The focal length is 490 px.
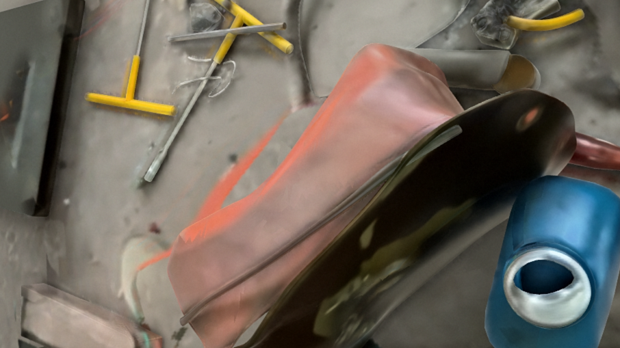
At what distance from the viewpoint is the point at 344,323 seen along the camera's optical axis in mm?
383

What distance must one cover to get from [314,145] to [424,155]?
8.4 cm

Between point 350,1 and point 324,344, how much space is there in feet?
1.219

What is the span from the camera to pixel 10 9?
888 mm

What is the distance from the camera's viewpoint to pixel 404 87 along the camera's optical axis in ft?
1.144

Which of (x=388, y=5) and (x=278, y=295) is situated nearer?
(x=278, y=295)

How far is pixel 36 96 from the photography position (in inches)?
32.09

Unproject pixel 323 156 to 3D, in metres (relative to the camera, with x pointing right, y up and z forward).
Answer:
(0.008, 0.011, 0.327)

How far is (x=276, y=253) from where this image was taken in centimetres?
31.5

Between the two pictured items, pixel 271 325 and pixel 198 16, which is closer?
pixel 271 325

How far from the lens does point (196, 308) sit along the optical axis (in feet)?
1.204

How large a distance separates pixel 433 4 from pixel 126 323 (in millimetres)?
572

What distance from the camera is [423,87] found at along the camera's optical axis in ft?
1.162

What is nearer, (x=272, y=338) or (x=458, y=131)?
(x=458, y=131)

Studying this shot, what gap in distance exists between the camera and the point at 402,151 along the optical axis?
0.288m

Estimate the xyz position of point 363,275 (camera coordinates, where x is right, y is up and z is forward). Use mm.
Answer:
(37, -71, 340)

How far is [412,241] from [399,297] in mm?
115
